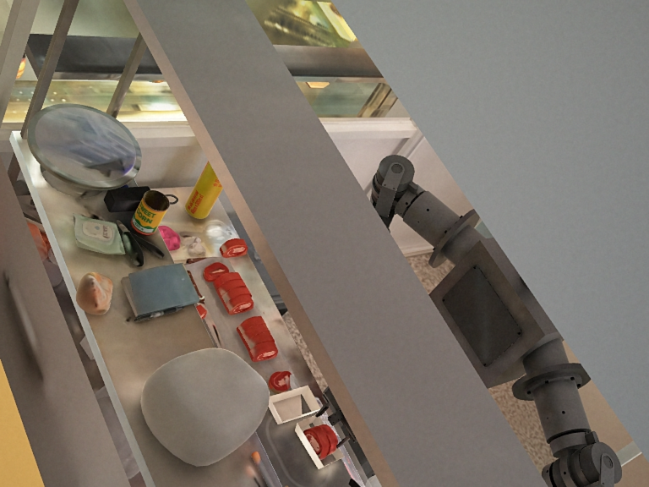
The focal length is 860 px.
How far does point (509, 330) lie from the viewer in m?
2.348

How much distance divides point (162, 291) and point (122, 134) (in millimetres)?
487

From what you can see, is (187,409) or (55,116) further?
(55,116)

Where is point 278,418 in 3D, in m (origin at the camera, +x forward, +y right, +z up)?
(2.426, -0.130, -0.491)

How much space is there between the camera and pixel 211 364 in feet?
6.649

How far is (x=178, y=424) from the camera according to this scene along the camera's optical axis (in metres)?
1.952

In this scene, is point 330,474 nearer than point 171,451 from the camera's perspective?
No

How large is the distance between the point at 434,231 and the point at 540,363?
485 millimetres

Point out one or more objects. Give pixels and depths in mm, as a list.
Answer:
- green wet wipes pack (92, 236): 2261 mm
- cake turntable (80, 166): 2287 mm
- blue notebook (171, 287): 2292 mm
- red sliced food (264, 349): 2644 mm

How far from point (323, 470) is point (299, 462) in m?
0.073

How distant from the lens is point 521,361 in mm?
2387

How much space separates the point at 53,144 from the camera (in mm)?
2291

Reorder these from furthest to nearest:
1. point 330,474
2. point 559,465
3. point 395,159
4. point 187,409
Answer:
point 395,159, point 330,474, point 559,465, point 187,409

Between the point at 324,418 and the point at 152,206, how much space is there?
2.662 ft

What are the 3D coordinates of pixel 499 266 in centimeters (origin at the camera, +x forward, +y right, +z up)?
(236.4, 48.1, -6.4)

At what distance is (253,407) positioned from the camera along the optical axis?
2.017 m

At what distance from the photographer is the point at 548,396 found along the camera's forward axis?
7.472 feet

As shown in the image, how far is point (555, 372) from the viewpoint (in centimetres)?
226.3
